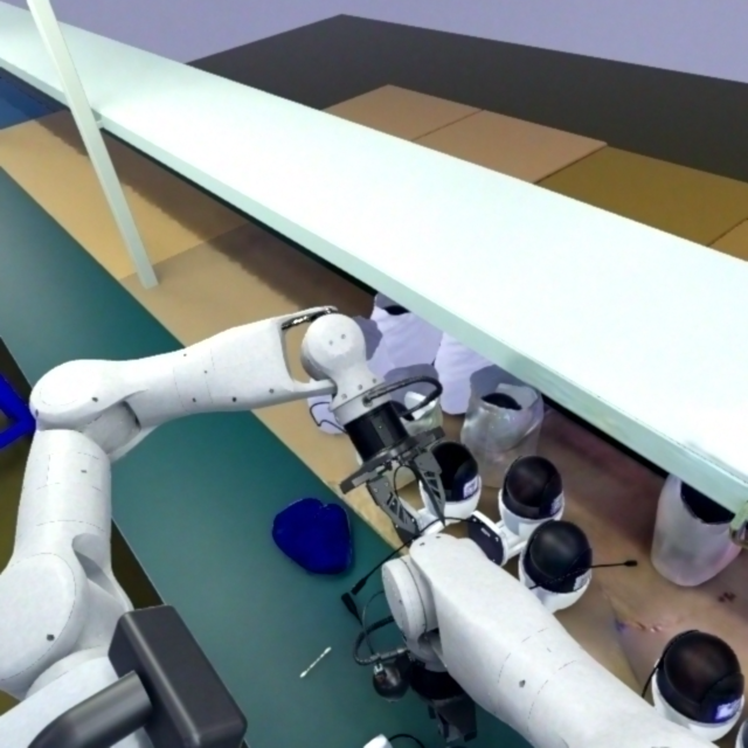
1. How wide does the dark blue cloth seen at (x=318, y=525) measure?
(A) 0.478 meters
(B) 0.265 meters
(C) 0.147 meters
C
